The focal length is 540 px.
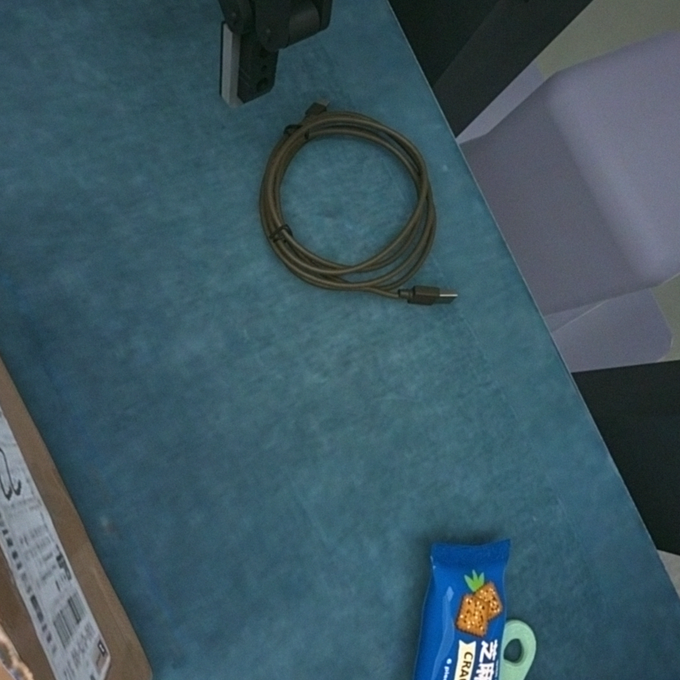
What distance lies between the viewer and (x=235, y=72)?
21.5 centimetres

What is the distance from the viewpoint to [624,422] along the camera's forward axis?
1.591ft

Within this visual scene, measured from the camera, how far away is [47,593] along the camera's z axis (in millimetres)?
185

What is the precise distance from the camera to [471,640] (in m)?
0.291

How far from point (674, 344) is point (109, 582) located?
149.4cm

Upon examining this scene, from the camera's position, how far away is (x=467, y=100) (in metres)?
0.619

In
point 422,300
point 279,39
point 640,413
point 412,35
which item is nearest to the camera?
point 279,39

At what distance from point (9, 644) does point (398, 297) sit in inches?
10.22

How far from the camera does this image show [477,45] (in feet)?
1.601

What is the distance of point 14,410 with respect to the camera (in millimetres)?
252

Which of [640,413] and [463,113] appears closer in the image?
[640,413]

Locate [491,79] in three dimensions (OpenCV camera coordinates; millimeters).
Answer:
(166, -285, 587)

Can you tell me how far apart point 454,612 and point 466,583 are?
0.056ft

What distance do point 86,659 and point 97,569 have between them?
7.6cm

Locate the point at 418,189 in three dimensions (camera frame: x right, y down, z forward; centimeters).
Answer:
(5.1, -9.9, 35.2)

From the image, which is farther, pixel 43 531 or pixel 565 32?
pixel 565 32

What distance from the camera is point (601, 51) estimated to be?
4.792 ft
